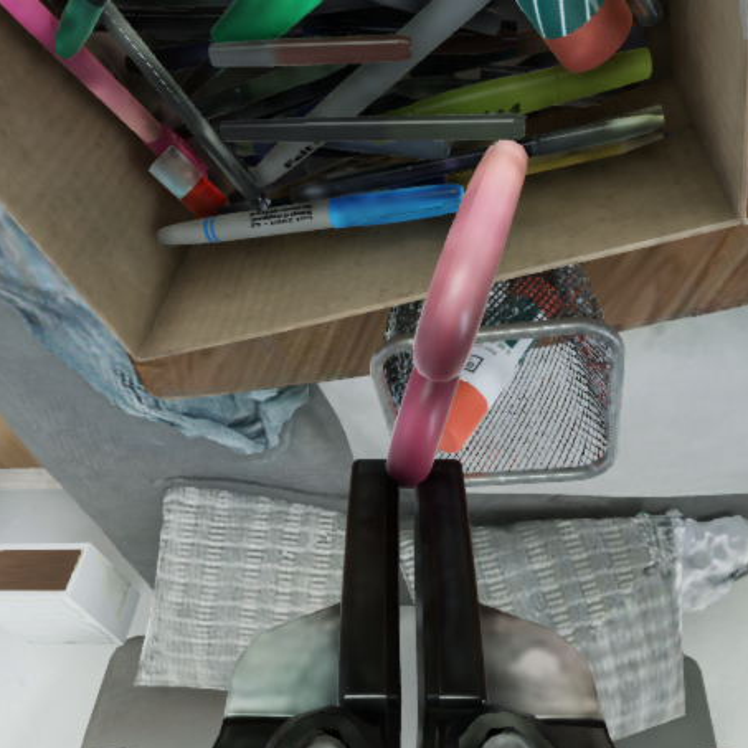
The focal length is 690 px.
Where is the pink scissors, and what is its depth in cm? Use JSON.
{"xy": [431, 388], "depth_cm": 9.0}
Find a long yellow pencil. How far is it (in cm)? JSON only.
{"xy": [557, 160], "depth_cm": 25.3}
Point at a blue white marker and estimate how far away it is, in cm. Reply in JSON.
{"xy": [240, 227], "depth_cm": 28.8}
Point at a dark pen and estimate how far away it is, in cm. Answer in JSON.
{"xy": [332, 185], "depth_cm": 26.8}
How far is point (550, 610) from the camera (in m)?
1.20
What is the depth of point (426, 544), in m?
0.09
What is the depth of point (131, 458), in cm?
140.8
